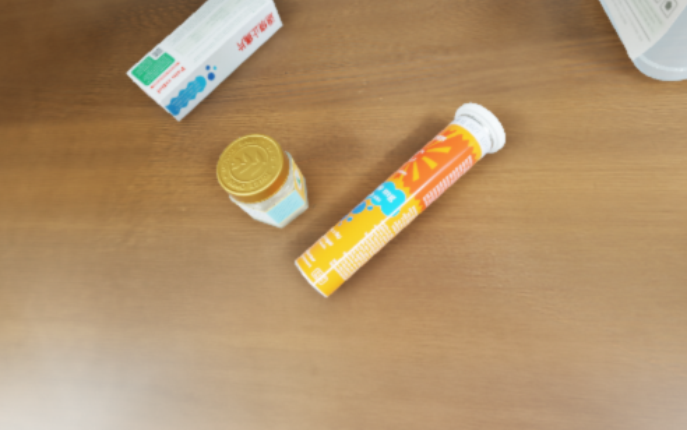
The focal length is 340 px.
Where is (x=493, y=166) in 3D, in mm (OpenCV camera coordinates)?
(95, -30, 216)

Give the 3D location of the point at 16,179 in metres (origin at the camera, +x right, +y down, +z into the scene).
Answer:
(-0.274, -0.030, 0.286)

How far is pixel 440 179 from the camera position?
191 millimetres

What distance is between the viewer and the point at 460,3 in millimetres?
269

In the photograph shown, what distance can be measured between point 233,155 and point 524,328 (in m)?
0.182

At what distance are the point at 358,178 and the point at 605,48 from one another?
0.189m

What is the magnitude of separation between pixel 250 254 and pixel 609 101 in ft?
0.819

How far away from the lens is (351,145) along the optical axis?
0.240 meters

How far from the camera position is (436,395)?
177 mm

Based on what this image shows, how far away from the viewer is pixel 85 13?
0.355m

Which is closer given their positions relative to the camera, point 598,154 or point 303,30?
point 598,154

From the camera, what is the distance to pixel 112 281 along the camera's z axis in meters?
0.235

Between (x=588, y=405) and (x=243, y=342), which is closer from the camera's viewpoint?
(x=588, y=405)

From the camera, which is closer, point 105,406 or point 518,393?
point 518,393

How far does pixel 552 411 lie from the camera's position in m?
0.166

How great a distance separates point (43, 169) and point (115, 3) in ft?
0.631

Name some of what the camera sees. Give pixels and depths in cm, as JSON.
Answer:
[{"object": "orange tube", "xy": [360, 224], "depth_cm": 18.7}, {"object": "white box", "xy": [236, 31], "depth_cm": 26.7}, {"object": "small jar", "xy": [284, 207], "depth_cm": 20.6}]

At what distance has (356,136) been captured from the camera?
0.242 meters
